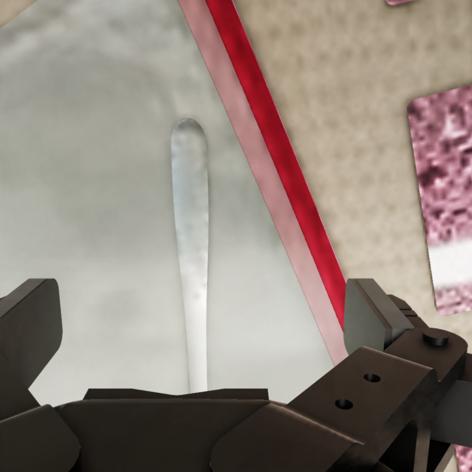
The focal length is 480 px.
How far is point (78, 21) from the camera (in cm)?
16.4
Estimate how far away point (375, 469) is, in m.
0.062
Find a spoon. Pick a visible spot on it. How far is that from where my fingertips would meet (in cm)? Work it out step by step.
Where the fingertips would meet: at (203, 301), depth ≈ 14.8 cm
Spoon: at (196, 222), depth ≈ 17.8 cm
Forward = object depth - fingertip depth = 17.8 - 14.8 = 3.0 cm
Right of the fingertips ≈ -0.5 cm
Down from the fingertips ≈ -2.5 cm
Straight-line distance = sqrt(forward^2 + right^2 + down^2) = sqrt(3.0^2 + (-0.5)^2 + (-2.5)^2) = 3.9 cm
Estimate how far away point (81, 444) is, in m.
0.067
